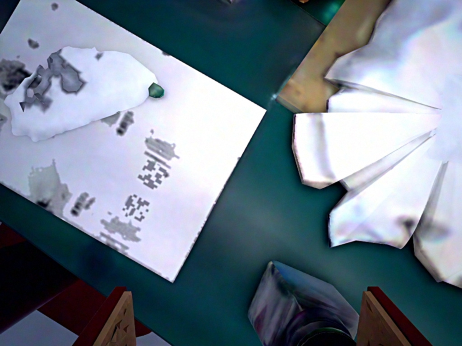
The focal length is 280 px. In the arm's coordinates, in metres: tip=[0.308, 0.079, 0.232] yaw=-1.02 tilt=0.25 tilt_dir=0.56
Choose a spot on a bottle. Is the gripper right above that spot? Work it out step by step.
Bottle: at (268, 306)
Where the gripper would land: (236, 224)
Gap right in the image ≈ 0.025 m
Gap up in the image ≈ -0.059 m
Image right, in the arm's axes = (cos(yaw), sin(yaw)) = (cos(-1.02), sin(-1.02)) = (0.523, -0.852)
Image up, in the arm's axes = (-sin(yaw), cos(yaw)) = (0.852, 0.523)
Move = gap right × image right + gap up × image up = 0.025 × (0.523, -0.852) + (-0.059) × (0.852, 0.523) = (-0.037, -0.052) m
Goal = tip + move = (0.308, 0.079) + (-0.037, -0.052) = (0.271, 0.027) m
Length of the move = √((-0.037)² + (-0.052)²) = 0.064 m
Lined up (within 0.02 m)? 0.064 ≥ 0.02, so no
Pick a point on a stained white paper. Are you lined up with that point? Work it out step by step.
Stained white paper: at (134, 173)
Where the gripper would land: (236, 224)
Gap right in the image ≈ -0.102 m
Gap up in the image ≈ 0.052 m
Image right, in the arm's axes = (cos(yaw), sin(yaw)) = (cos(-1.02), sin(-1.02)) = (0.523, -0.852)
Image up, in the arm's axes = (-sin(yaw), cos(yaw)) = (0.852, 0.523)
Move = gap right × image right + gap up × image up = -0.102 × (0.523, -0.852) + 0.052 × (0.852, 0.523) = (-0.009, 0.114) m
Goal = tip + move = (0.308, 0.079) + (-0.009, 0.114) = (0.299, 0.193) m
Length of the move = √((-0.009)² + 0.114²) = 0.114 m
Lined up (within 0.02 m)? 0.114 ≥ 0.02, so no
